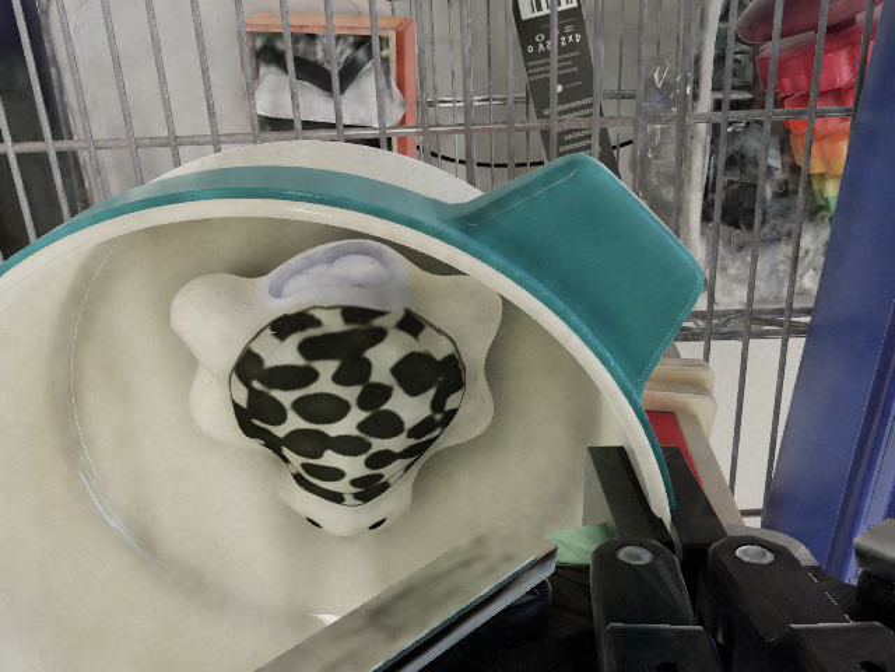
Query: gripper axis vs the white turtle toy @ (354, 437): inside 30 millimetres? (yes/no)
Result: no
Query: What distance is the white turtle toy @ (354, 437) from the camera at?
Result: 173 millimetres from the camera.
